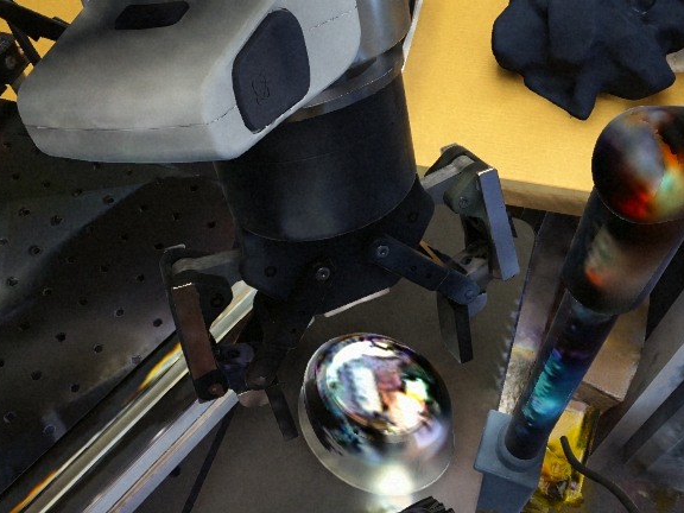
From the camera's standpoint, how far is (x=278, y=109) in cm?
16.5

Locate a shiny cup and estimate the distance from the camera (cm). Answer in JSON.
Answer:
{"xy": [377, 442], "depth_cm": 29.8}

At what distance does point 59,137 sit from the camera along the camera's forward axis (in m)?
0.166

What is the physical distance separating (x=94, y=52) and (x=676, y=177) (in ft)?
0.472

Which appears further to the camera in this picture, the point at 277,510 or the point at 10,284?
the point at 10,284

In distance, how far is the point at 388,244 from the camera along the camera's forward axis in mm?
259

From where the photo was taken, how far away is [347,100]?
0.657 feet

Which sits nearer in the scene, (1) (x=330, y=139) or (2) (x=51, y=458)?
(1) (x=330, y=139)

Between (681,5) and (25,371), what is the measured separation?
0.619m

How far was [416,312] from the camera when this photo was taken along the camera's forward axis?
0.398 meters

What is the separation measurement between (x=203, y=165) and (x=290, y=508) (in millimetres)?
253

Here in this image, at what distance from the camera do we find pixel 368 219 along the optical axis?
0.744ft

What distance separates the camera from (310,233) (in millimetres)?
225

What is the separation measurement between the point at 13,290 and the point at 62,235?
46mm

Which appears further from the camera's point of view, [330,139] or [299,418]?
[299,418]

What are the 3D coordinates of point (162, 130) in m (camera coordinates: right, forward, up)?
(-0.041, 0.150, 0.029)

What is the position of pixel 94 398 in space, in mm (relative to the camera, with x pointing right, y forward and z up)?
(-138, 367, -79)

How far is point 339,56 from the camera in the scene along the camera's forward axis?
182 mm
